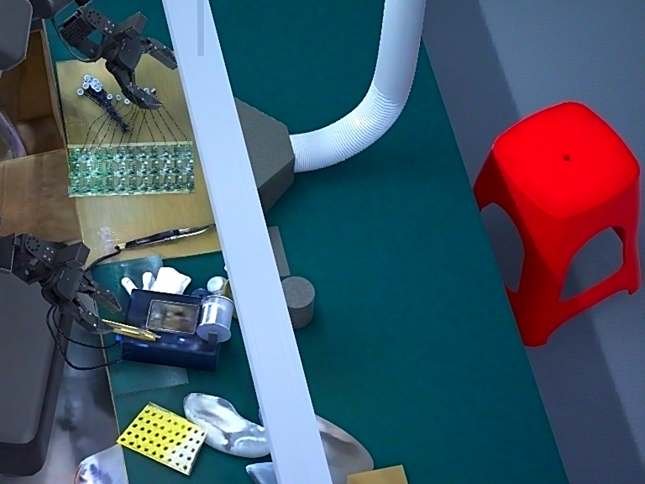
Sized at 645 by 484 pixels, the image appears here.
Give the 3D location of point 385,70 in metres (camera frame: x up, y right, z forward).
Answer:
(0.355, 0.131, 4.178)

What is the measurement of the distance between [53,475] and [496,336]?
48.39 inches

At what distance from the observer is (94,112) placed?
14.779 feet

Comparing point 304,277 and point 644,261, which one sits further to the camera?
point 644,261

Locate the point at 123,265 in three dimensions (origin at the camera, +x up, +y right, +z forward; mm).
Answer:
(-51, -420, 4270)

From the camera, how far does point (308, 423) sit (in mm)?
2508

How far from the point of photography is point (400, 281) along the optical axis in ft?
14.068

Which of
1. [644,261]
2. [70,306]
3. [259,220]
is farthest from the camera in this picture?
[644,261]

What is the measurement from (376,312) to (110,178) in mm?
662

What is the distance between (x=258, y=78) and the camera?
4.586 metres

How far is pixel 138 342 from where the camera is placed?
4079 mm

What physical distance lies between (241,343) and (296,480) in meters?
1.727

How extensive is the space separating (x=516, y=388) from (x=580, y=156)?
3.006ft

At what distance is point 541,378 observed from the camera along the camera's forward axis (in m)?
5.045

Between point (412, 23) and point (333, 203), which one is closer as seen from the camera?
point (412, 23)

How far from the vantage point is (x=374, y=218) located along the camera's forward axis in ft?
14.362

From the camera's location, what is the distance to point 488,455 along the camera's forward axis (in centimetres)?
405.8
